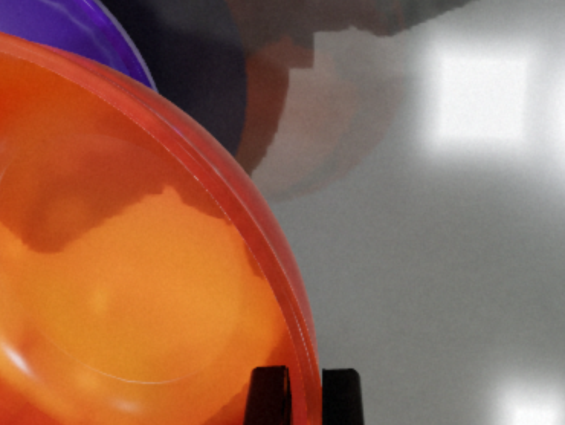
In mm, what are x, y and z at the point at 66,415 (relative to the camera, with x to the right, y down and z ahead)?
(-56, 52, 247)

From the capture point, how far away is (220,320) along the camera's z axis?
8.87 inches

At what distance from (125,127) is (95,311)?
0.052 metres

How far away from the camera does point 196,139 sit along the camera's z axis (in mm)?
165

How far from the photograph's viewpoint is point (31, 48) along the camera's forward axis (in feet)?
0.513

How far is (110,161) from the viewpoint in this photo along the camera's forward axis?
0.218 metres

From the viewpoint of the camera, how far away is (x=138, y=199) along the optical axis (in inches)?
8.66

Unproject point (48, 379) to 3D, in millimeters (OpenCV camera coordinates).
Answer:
(-61, 43, 248)

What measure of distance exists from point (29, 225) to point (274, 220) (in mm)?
85

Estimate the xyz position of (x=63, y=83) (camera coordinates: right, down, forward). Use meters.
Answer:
(-0.048, -0.029, 0.204)

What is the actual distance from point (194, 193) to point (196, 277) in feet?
0.071

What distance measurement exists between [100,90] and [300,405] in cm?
8.5

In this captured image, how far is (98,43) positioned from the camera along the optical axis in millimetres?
283

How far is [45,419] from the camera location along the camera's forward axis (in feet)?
0.808

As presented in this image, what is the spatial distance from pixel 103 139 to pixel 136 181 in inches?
0.49

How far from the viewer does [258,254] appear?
0.515ft

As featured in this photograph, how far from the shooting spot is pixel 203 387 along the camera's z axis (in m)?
0.233
